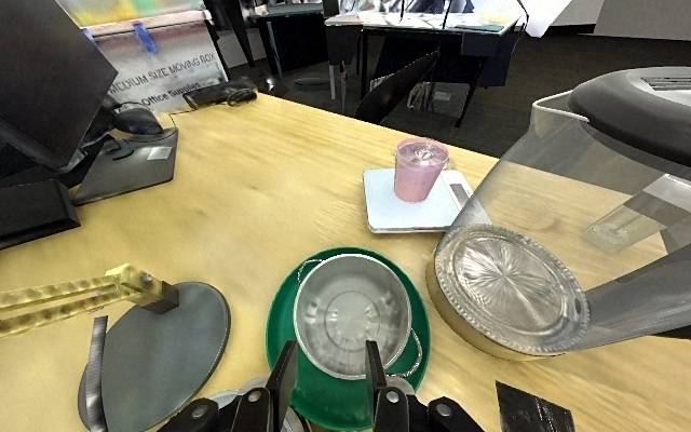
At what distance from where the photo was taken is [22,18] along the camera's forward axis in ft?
1.059

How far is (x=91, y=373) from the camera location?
0.156m

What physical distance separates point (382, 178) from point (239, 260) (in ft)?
0.929

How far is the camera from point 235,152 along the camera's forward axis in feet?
1.664

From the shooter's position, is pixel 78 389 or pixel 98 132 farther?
pixel 98 132

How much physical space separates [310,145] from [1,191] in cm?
60.8

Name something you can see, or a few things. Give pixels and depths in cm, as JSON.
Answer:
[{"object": "pink translucent cup", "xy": [417, 153], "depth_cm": 33.7}, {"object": "office chair", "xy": [373, 102], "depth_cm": 79.2}, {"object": "desk lamp", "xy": [164, 355], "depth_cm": 22.5}, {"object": "silver metal pot", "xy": [354, 291], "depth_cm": 27.0}]

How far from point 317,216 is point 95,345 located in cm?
27.1

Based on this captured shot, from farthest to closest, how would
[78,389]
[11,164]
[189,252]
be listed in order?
[11,164]
[189,252]
[78,389]

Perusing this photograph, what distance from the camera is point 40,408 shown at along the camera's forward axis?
206 millimetres

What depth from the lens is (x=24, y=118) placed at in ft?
0.795

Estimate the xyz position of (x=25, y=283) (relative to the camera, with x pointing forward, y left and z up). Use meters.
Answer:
(0.295, 0.469, -0.099)

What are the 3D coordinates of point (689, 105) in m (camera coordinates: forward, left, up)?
(0.084, -0.143, 0.046)

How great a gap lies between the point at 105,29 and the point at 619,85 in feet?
3.491

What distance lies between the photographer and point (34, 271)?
30.7 centimetres

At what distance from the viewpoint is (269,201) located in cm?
39.1

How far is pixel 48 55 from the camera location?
13.14 inches

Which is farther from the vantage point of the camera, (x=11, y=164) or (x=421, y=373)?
(x=11, y=164)
